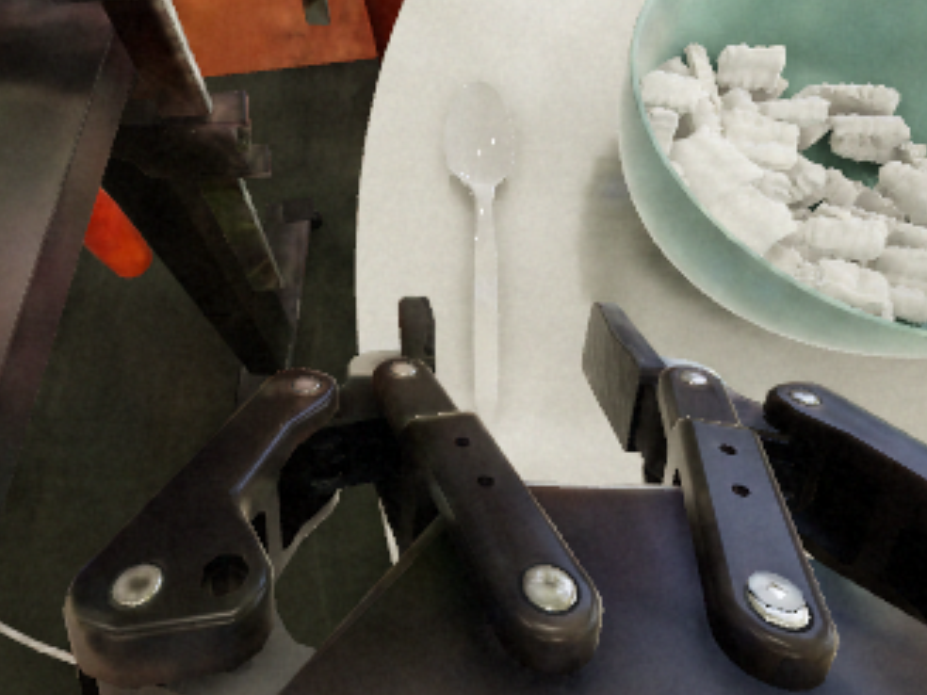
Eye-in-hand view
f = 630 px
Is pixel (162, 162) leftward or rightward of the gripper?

Left.

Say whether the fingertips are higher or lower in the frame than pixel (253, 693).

Higher.

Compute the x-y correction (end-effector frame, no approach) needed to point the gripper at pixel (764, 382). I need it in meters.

Right 0.106 m / down 0.048 m.

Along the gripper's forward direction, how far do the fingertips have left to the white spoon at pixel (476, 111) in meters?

0.128 m.

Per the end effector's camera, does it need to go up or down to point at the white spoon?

Up.

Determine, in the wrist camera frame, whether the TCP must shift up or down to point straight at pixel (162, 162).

Up.

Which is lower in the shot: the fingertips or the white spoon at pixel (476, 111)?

The fingertips.

